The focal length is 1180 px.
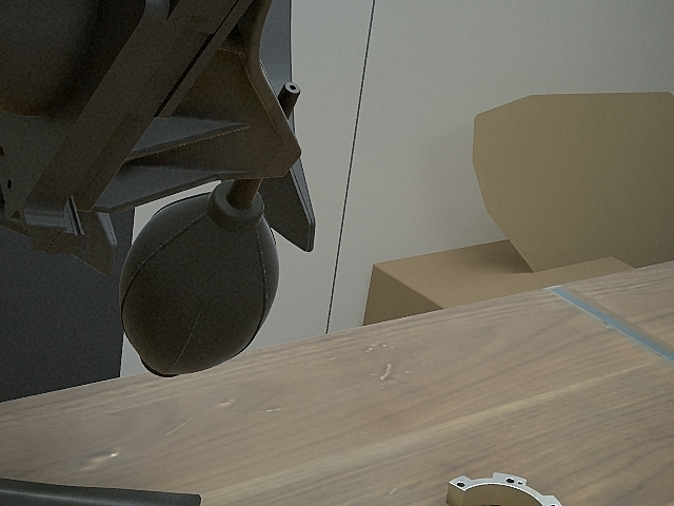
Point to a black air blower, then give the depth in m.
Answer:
(196,291), 0.381 m

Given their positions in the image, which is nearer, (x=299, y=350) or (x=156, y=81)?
(x=156, y=81)

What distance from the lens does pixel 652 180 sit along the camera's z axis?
6.848 ft

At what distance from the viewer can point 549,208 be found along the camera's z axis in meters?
1.93

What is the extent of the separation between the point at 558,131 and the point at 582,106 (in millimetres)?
60

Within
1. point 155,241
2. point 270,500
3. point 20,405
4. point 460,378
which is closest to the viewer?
point 155,241

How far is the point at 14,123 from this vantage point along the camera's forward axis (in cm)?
28.8

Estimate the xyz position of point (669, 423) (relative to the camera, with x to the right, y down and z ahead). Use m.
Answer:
(0.185, 0.095, 0.653)

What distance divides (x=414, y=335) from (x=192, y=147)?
390 millimetres

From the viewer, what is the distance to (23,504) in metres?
0.47

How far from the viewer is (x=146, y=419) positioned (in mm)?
578

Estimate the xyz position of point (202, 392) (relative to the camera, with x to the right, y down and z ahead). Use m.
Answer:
(-0.069, 0.072, 0.609)

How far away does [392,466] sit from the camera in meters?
0.57

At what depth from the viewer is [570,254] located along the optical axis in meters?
2.02

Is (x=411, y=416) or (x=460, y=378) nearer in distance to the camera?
(x=411, y=416)

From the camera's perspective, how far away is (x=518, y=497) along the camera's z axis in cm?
54.0

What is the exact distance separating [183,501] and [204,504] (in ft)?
0.09

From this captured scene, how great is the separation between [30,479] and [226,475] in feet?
0.29
